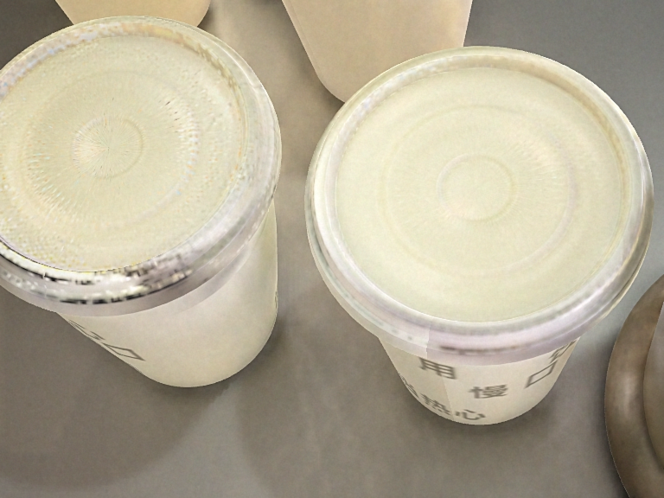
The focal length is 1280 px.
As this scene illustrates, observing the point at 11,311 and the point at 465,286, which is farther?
the point at 11,311

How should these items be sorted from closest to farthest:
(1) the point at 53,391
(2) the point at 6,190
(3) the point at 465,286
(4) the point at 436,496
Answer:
1. (3) the point at 465,286
2. (2) the point at 6,190
3. (4) the point at 436,496
4. (1) the point at 53,391

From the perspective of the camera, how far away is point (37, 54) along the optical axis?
32.7cm

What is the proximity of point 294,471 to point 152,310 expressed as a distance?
0.292 ft

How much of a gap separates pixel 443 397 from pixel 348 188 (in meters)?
0.078

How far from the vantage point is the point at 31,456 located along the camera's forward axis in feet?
1.285

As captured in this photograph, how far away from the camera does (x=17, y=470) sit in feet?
1.280

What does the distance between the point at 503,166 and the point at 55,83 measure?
0.116 meters

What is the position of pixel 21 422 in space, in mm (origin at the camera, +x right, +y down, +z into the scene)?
(-97, 54, 397)

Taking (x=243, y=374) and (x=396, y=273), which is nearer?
(x=396, y=273)

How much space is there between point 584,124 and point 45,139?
0.132 metres

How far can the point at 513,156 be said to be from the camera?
300 mm

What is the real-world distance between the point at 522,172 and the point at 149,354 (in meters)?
0.118

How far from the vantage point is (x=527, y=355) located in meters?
0.285

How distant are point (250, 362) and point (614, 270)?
5.80 inches

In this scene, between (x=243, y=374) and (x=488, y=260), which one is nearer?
(x=488, y=260)

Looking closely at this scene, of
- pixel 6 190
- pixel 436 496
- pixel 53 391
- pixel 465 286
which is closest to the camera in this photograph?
pixel 465 286

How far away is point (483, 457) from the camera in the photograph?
37.5 cm

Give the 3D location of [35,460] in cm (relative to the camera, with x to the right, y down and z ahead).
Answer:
(-9.1, 6.5, 39.1)

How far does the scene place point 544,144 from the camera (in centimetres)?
30.0

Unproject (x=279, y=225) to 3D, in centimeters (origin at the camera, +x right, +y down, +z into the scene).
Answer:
(-1.7, -0.8, 41.6)

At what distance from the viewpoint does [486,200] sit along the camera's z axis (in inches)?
11.67

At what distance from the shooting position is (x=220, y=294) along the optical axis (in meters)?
0.328
